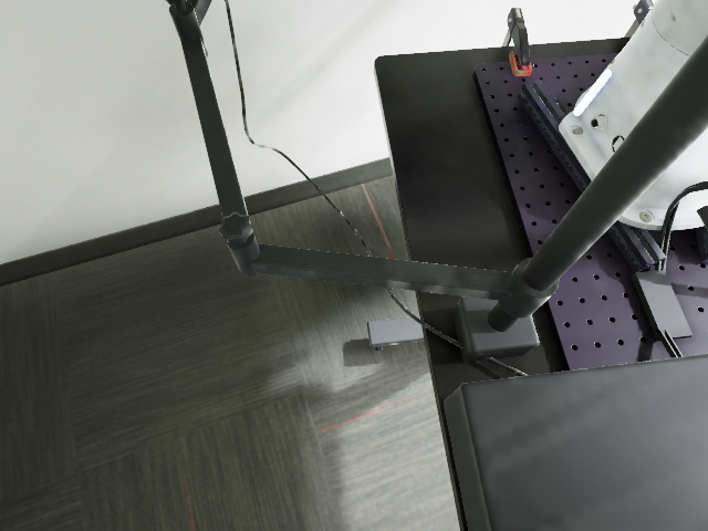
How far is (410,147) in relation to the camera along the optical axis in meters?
0.623

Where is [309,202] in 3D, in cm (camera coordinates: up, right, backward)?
(21.1, -15.1, -158.8)

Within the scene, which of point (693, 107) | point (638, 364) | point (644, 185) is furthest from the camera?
point (638, 364)

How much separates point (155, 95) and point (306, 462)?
0.974m

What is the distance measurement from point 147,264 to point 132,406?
1.420ft

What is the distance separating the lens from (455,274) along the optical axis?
0.396 meters

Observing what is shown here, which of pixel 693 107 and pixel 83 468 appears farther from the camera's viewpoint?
pixel 83 468

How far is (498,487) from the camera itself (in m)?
0.369

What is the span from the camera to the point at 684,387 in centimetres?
40.4

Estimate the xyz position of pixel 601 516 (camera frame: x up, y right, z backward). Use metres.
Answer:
(-0.193, 0.190, -0.361)

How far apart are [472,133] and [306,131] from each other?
762 millimetres

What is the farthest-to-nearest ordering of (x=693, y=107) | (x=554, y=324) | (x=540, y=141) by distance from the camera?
(x=540, y=141) > (x=554, y=324) > (x=693, y=107)

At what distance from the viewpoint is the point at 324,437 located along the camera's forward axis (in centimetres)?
127.1

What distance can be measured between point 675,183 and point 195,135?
1.040 m

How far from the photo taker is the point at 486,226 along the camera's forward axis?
573 mm

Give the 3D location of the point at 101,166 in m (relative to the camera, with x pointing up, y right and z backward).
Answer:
(0.246, -0.628, -1.168)

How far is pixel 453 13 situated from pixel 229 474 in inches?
50.53

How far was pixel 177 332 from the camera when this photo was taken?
4.550 ft

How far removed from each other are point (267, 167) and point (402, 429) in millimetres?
841

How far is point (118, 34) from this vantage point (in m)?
0.898

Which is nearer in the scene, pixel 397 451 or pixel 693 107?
pixel 693 107

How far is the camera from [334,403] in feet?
4.297
